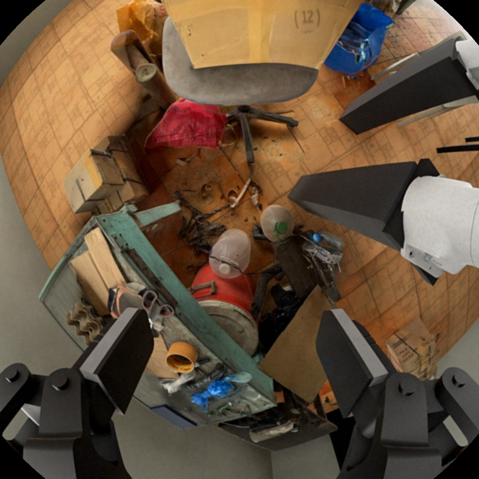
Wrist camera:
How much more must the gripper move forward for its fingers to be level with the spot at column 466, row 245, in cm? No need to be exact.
9
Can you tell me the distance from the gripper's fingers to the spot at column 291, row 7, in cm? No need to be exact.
43
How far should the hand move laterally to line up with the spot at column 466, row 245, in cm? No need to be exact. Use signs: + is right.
30
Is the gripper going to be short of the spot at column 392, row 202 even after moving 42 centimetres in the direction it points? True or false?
False.
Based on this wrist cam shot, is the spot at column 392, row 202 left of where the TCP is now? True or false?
False.
